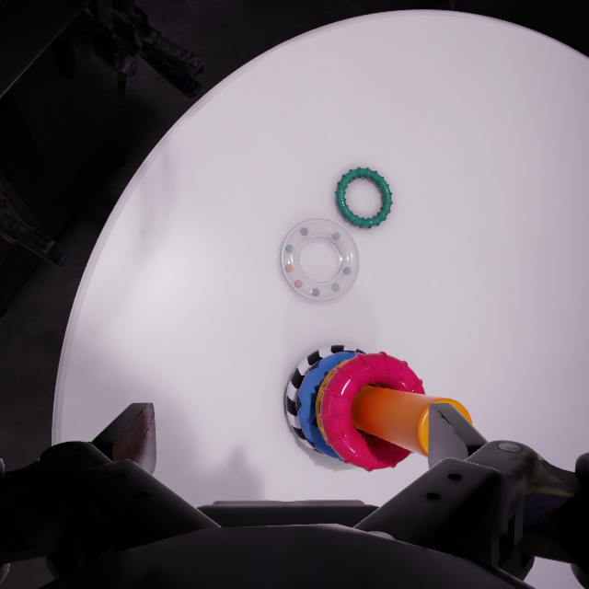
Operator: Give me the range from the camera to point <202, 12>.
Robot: Roughly 162.3 cm.
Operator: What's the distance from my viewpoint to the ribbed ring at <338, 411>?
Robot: It's roughly 40.1 cm from the lens.
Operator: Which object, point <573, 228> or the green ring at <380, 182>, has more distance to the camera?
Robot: It would be point <573, 228>.
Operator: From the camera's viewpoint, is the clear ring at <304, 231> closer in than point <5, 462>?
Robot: Yes
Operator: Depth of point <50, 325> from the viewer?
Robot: Point <50, 325> sits about 141.5 cm away.
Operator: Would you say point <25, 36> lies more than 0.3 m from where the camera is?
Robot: Yes
